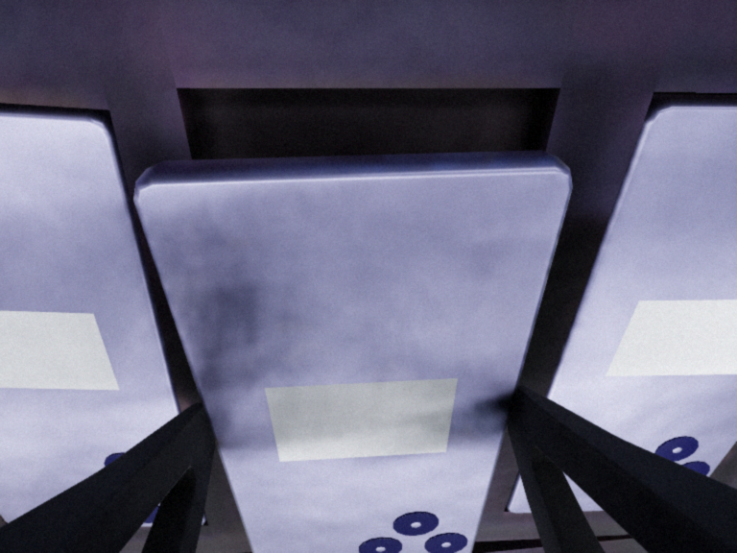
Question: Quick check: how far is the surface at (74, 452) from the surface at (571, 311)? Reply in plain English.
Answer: Roughly 16.2 centimetres in a straight line.

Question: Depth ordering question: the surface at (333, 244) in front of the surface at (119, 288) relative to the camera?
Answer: yes

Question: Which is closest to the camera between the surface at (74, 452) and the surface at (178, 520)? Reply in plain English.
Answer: Closer: the surface at (178, 520)

